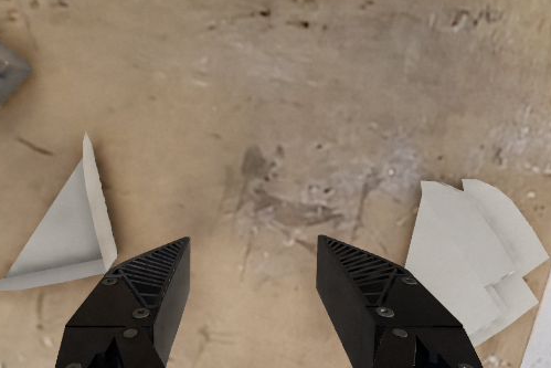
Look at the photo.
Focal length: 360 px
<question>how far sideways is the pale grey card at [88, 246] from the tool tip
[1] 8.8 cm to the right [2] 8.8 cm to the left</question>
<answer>2</answer>
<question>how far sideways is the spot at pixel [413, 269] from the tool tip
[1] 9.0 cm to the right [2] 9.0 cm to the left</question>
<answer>1</answer>
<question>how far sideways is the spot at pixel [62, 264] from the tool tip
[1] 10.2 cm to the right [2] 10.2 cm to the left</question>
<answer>2</answer>
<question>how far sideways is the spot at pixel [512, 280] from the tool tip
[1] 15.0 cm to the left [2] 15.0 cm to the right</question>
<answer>2</answer>
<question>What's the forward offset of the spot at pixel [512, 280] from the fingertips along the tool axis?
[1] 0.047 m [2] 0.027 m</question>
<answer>2</answer>
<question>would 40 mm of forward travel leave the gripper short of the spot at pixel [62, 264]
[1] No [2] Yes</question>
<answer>1</answer>
